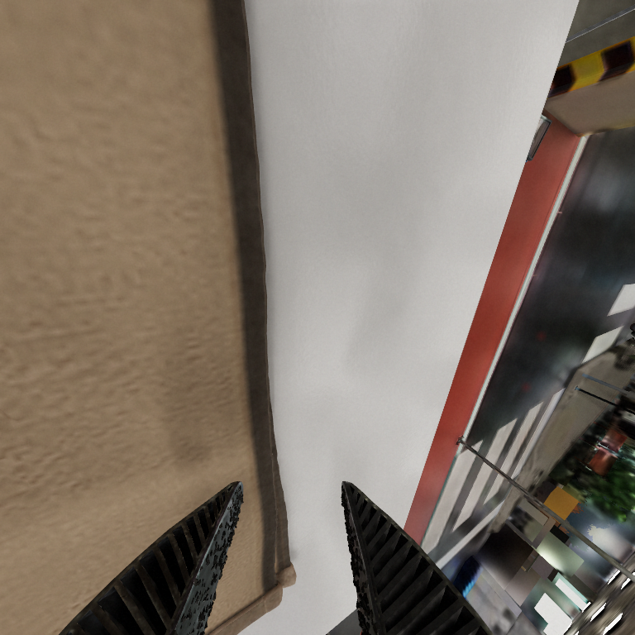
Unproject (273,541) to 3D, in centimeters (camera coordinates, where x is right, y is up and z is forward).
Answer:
(-2.9, -14.6, 15.4)

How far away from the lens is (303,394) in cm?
13.3

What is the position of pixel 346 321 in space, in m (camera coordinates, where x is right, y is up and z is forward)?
(0.015, -0.002, 0.128)

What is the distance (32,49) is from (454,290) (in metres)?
0.197

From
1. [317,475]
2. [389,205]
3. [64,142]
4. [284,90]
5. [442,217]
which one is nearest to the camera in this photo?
[64,142]

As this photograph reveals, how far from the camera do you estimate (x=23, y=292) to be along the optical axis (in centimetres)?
6.1

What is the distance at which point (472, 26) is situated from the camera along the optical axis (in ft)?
0.339

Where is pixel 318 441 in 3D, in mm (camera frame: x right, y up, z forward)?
(1, -80, 153)

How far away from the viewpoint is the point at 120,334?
0.242 feet

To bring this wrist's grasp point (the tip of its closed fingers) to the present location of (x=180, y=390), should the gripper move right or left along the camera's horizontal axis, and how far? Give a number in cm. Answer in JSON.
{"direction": "left", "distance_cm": 4.1}

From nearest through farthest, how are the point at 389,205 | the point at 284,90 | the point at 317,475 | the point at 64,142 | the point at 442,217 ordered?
the point at 64,142 → the point at 284,90 → the point at 389,205 → the point at 442,217 → the point at 317,475

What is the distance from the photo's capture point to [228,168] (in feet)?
0.233

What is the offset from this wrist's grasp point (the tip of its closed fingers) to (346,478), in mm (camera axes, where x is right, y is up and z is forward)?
(33, -56, 82)

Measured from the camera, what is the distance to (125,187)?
62 millimetres

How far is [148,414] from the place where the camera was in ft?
0.283

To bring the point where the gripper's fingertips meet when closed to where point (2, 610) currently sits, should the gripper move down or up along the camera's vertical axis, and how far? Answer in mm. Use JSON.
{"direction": "down", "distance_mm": 36}

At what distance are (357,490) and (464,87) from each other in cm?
18.5

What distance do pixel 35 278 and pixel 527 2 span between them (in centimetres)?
22.7

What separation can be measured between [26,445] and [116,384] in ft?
0.097

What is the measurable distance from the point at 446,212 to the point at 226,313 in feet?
0.431

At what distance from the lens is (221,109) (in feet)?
0.215

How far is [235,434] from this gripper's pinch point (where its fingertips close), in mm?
32

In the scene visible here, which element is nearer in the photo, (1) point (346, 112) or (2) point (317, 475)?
(1) point (346, 112)

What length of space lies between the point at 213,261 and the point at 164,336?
0.099 feet

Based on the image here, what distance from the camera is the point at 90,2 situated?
0.049 m

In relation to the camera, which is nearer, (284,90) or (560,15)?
(284,90)

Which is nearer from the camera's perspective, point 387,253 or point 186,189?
point 186,189
